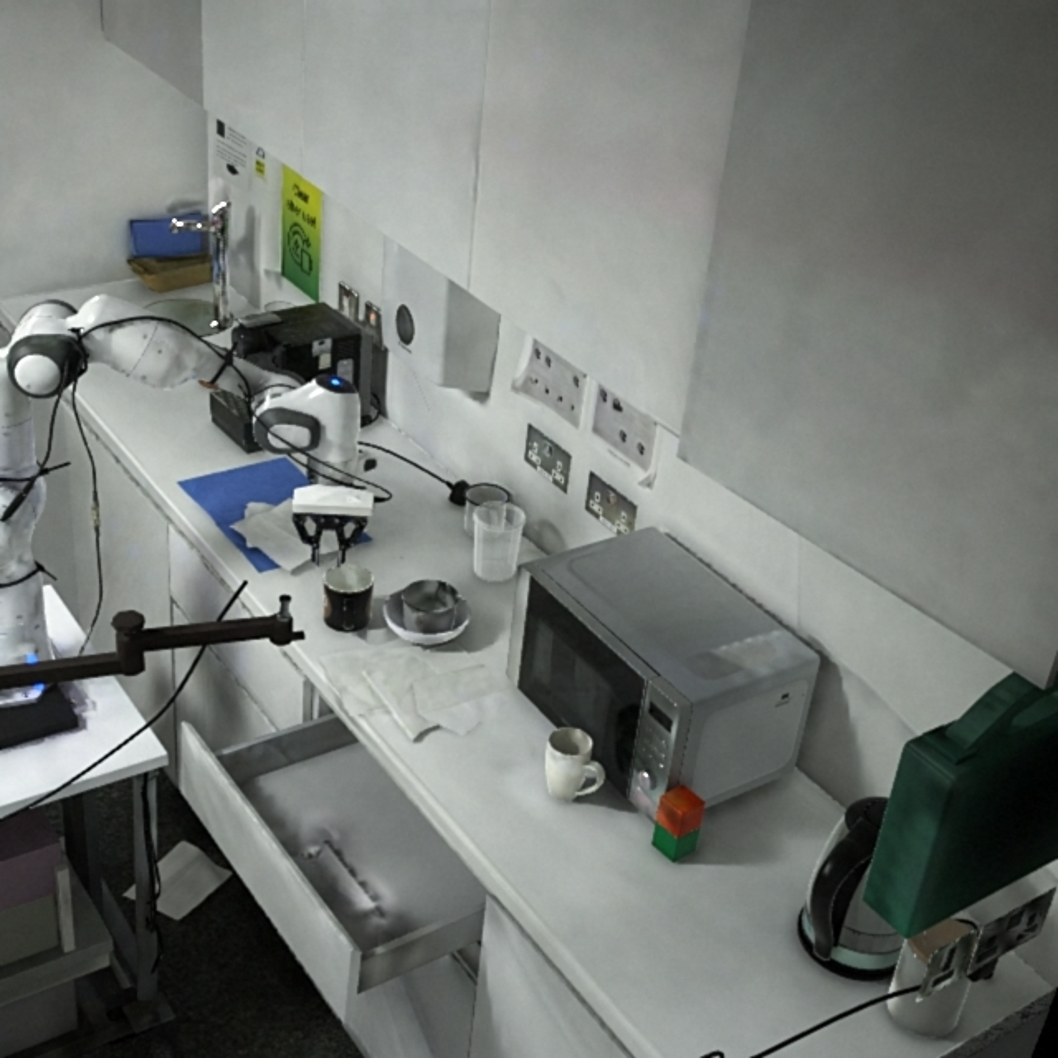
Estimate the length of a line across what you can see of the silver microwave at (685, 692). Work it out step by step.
True span: about 52.6 cm
Opposite edges: (541, 557), (777, 778)
Span in pixels = sqrt((777 - 541)^2 + (778 - 557)^2) = 323 px
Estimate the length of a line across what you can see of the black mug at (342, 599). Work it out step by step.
True span: about 8.8 cm
Opposite edges: (322, 599), (371, 599)
Span in pixels = 371 - 322 = 49 px
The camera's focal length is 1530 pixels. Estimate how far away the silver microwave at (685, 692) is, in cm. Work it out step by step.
Depth = focal length * true span / span in pixels = 1530 * 52.6 / 323 = 249.2 cm
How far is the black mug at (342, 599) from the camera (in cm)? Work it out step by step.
Depth = focal length * true span / span in pixels = 1530 * 8.8 / 49 = 274.8 cm
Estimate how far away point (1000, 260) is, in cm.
160.9
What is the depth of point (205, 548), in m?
2.979
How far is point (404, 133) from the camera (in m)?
2.577
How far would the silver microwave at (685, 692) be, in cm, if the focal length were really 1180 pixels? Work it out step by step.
Depth = focal length * true span / span in pixels = 1180 * 52.6 / 323 = 192.2 cm
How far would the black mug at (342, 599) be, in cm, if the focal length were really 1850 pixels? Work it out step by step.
Depth = focal length * true span / span in pixels = 1850 * 8.8 / 49 = 332.2 cm
